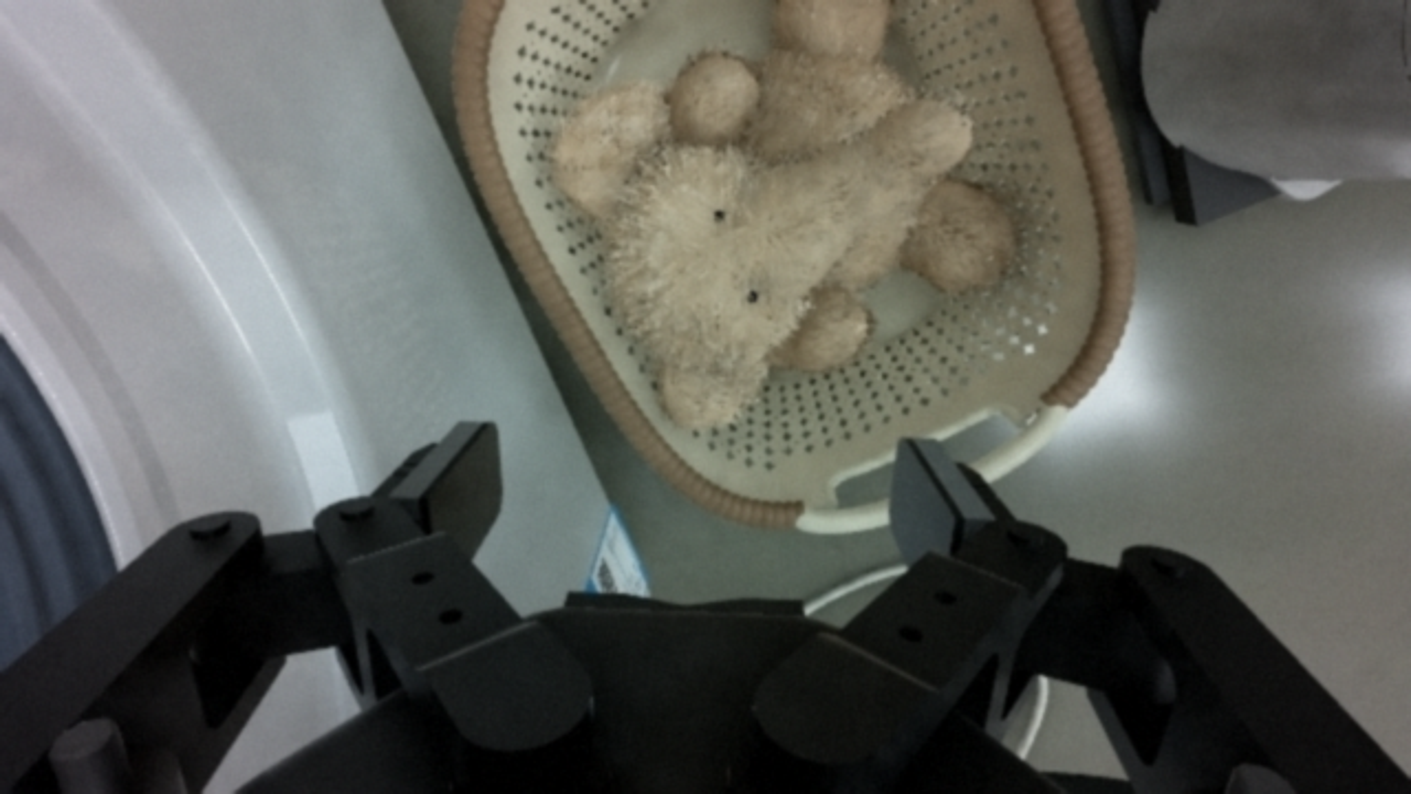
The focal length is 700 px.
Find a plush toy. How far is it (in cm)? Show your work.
Location: (682, 177)
Edge pixels: (602, 285), (967, 106)
Span in pixels = sqrt((967 - 602)**2 + (285 - 106)**2) = 407 px
Physical span ~ 17.3 cm
Distance = focal length * physical span / span in pixels = 700 * 17.3 / 407 = 29.8 cm
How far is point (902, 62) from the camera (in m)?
0.402
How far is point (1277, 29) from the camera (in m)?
0.305
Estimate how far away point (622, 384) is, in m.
0.328
